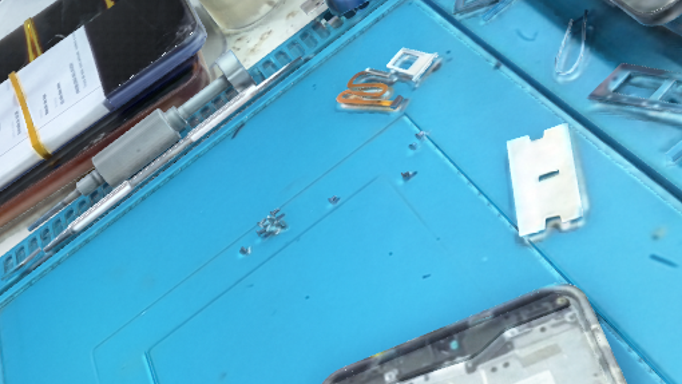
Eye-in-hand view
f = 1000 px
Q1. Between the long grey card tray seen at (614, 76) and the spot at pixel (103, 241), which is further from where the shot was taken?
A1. spot at pixel (103, 241)

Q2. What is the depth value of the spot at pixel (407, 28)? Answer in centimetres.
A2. 39.3

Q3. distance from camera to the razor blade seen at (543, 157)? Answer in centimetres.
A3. 30.3

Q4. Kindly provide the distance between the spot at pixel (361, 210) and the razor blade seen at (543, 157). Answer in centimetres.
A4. 6.5

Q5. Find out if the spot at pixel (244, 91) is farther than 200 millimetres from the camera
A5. yes

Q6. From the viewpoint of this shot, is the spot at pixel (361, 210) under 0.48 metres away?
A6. yes

